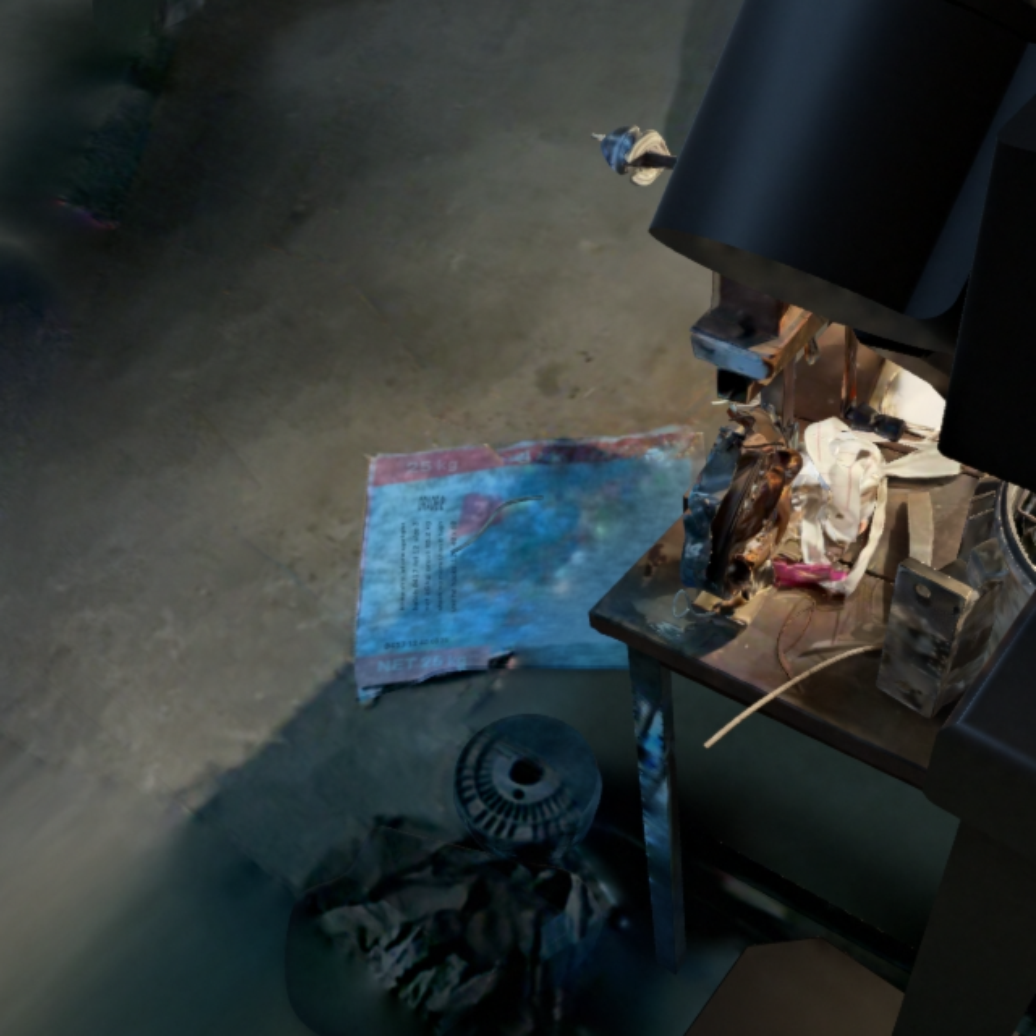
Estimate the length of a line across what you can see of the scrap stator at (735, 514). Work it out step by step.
Actual size ≈ 13.4 cm
Edges: (701, 590), (776, 427)
Size in the image = √((776 − 701)² + (590 − 427)²) = 179 px
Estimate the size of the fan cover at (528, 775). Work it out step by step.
Actual size ≈ 21.8 cm
Edges: (512, 859), (541, 715)
Size in the image = √((541 − 512)² + (859 − 715)²) = 147 px
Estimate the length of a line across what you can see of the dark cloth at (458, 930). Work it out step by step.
Actual size ≈ 45.4 cm
Edges: (288, 930), (601, 930)
Size in the image = 601 − 288 = 313 px
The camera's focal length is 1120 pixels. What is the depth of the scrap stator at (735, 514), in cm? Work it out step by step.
Depth = focal length × actual size ÷ size in the image = 1120 × 13.4 ÷ 179 = 83.8 cm
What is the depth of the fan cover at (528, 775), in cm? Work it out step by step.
Depth = focal length × actual size ÷ size in the image = 1120 × 21.8 ÷ 147 = 166.1 cm
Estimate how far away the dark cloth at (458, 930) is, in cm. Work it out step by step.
Depth = focal length × actual size ÷ size in the image = 1120 × 45.4 ÷ 313 = 162.5 cm
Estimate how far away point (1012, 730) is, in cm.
31.0
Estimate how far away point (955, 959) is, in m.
0.415
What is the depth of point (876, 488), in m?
1.017
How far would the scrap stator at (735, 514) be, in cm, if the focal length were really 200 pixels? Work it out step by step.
Depth = focal length × actual size ÷ size in the image = 200 × 13.4 ÷ 179 = 15.0 cm
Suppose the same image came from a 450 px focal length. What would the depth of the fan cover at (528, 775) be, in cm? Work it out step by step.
Depth = focal length × actual size ÷ size in the image = 450 × 21.8 ÷ 147 = 66.7 cm
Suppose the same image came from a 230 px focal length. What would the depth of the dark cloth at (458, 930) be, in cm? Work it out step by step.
Depth = focal length × actual size ÷ size in the image = 230 × 45.4 ÷ 313 = 33.4 cm
